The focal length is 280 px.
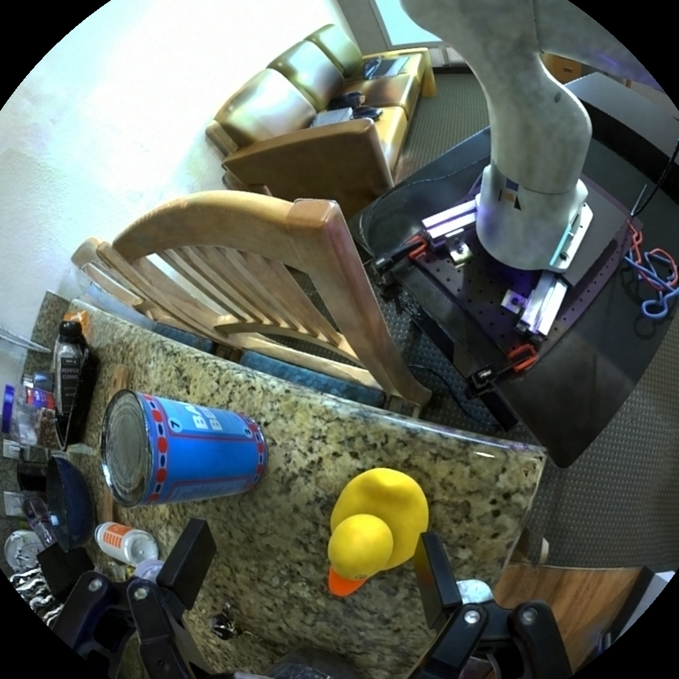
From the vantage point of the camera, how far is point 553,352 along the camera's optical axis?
34.0cm

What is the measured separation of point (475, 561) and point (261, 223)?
0.292 m

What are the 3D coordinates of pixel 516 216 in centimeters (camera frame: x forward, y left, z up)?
(26.6, -20.9, 14.6)

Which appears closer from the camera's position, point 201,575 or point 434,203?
point 201,575

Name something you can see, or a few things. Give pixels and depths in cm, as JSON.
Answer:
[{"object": "blue can", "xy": [227, 443], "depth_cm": 17.4}, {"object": "wooden chair", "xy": [315, 242], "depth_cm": 18.7}, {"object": "white container", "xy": [124, 544], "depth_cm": 18.5}, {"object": "yellow rubber duck", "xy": [382, 532], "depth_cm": 11.8}, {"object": "dark blue bowl", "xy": [61, 488], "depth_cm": 30.8}]

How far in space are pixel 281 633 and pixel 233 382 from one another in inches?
9.79

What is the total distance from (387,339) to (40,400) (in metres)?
0.736

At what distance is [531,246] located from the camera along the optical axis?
0.291 m

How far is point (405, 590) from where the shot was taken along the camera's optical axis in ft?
0.458

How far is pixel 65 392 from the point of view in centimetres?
33.7

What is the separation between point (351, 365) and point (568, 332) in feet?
3.153

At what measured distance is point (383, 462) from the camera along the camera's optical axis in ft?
0.587

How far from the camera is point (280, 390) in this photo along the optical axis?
23.0 cm

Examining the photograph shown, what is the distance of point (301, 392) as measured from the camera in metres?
0.225

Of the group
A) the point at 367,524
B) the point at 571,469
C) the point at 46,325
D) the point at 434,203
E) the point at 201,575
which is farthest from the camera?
the point at 571,469

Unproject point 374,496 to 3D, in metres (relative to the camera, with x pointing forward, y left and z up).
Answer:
(0.148, -0.021, -0.092)

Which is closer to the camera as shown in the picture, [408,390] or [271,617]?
[271,617]

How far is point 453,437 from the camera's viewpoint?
172 millimetres
